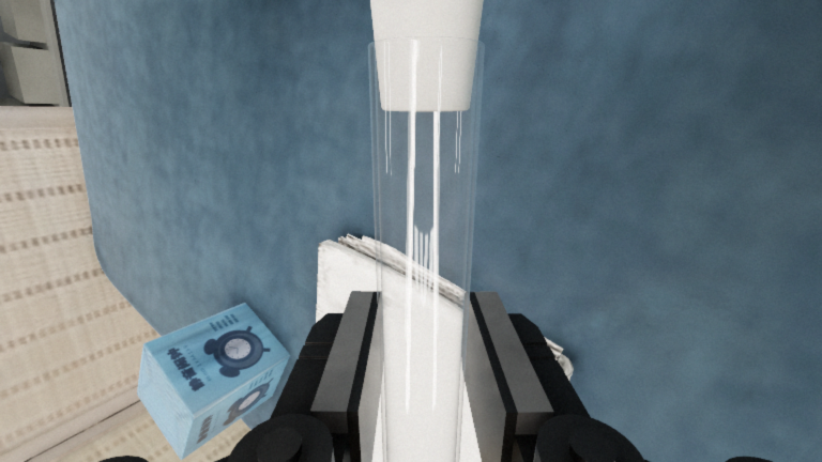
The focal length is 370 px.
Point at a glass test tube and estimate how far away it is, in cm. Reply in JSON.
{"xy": [412, 118], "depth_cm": 5.8}
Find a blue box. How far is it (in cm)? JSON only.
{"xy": [182, 385], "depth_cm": 26.5}
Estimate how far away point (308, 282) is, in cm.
28.1
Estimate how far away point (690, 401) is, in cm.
15.1
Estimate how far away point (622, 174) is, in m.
0.146
